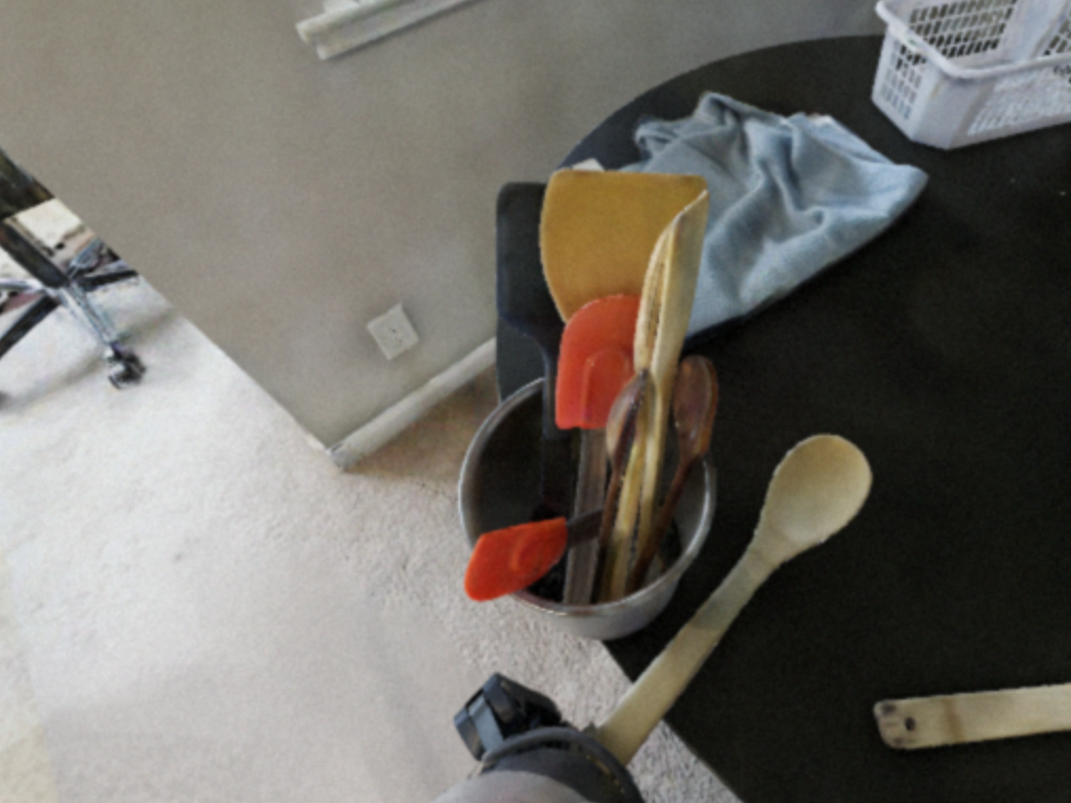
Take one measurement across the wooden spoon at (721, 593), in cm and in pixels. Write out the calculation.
True size ~ 25.7 cm
Edges: (598, 729), (855, 447)
Apparent size = sqrt((855 - 598)**2 + (729 - 447)**2) = 382 px
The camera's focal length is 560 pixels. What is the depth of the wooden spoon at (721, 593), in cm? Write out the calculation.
Depth = focal length * true size / apparent size = 560 * 25.7 / 382 = 37.7 cm
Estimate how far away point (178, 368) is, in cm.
148.1
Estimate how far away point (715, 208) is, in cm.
64.4
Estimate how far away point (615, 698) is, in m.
1.020
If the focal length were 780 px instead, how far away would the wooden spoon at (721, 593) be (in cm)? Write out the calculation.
Depth = focal length * true size / apparent size = 780 * 25.7 / 382 = 52.5 cm
